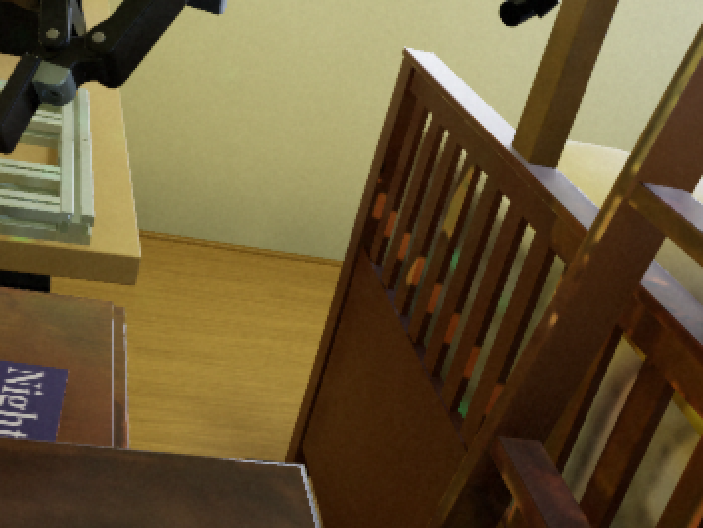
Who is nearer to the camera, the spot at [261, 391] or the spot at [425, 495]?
Looks like the spot at [425, 495].
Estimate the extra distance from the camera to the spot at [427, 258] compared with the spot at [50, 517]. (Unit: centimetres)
131 centimetres.
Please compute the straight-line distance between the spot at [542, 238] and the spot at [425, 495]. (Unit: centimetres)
Estimated: 43 centimetres.
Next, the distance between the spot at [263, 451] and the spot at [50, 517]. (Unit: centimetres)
That's roughly 189 centimetres.
